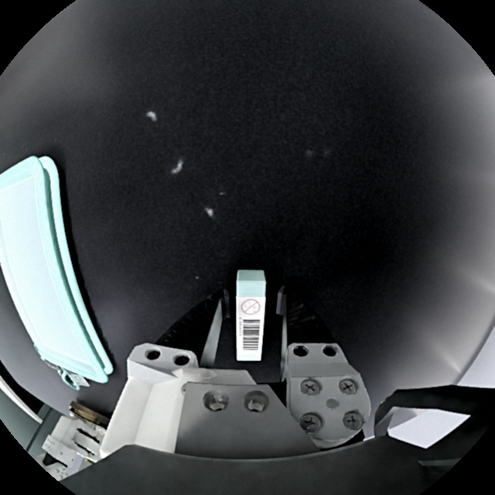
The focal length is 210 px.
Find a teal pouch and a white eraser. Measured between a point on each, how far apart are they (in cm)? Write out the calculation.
Teal pouch: pixel (47, 275), depth ≈ 10.2 cm
White eraser: pixel (248, 307), depth ≈ 10.7 cm
Difference in the image plane ≈ 14.9 cm
Depth difference = 10.7 - 10.2 = 0.5 cm
Distance = √(difference in the image plane² + depth difference²) = √(14.9² + 0.5²) = 14.9 cm
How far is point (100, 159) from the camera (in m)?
0.10
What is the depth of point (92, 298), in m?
0.12
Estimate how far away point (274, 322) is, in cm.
12.9
